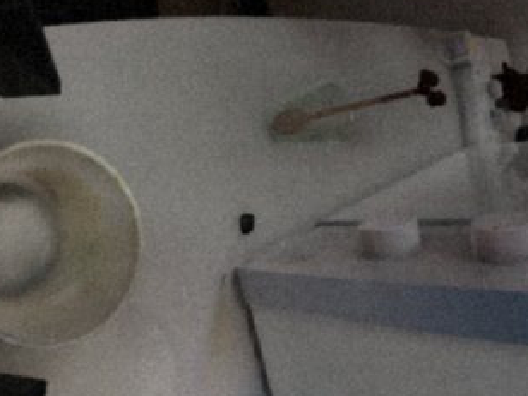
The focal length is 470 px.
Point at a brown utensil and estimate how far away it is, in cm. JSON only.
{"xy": [424, 81], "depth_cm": 30.0}
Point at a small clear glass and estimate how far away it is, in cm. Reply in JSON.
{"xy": [285, 119], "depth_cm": 33.3}
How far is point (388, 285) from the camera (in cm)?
23.3
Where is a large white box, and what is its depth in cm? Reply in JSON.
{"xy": [489, 256], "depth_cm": 21.2}
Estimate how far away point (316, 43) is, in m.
0.409
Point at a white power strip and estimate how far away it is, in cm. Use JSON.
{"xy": [480, 131], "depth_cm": 58.7}
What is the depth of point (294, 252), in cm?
32.9
